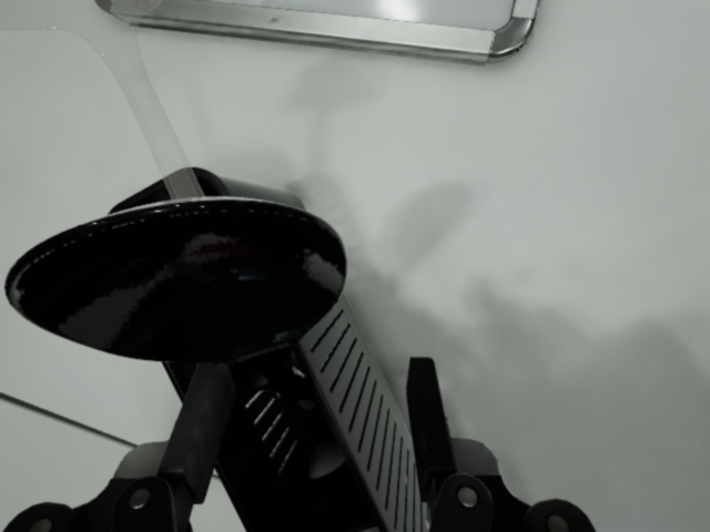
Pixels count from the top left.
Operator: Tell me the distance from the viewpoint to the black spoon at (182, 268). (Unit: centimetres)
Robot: About 8.9 centimetres
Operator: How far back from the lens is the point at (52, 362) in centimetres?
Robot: About 32.8 centimetres
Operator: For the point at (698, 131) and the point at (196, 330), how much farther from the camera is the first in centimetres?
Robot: About 11.0 centimetres
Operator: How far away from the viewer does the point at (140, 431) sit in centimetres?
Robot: About 32.1 centimetres
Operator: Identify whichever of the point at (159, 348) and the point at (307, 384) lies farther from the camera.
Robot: The point at (307, 384)
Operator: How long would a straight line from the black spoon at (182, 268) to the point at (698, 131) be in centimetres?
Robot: About 26.9 centimetres
